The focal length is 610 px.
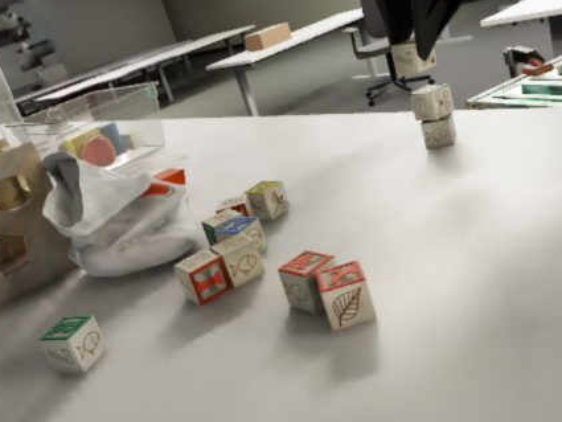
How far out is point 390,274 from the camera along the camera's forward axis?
43.8cm

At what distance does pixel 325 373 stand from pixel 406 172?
0.311 meters

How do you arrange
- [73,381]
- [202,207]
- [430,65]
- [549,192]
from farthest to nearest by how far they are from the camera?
[202,207] → [430,65] → [549,192] → [73,381]

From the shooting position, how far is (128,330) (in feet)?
1.572

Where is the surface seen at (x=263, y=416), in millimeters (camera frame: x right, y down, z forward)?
(-10, 113, 336)

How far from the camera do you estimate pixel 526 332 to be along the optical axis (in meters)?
0.336

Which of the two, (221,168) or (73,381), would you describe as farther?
(221,168)

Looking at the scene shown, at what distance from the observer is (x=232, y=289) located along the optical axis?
492 millimetres

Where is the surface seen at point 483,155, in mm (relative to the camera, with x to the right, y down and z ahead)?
(197, -54, 597)

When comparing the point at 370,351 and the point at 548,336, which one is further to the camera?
the point at 370,351

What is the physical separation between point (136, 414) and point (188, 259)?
0.149 m

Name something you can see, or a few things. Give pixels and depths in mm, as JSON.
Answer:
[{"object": "white bag", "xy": [128, 225], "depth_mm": 571}, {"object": "letter block", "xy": [406, 56], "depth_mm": 609}]

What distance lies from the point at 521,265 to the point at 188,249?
0.987ft

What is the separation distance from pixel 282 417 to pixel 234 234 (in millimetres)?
213

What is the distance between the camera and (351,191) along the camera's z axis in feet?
2.018

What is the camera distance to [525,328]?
1.113ft

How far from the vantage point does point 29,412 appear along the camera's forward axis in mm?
411

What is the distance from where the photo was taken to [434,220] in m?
0.498
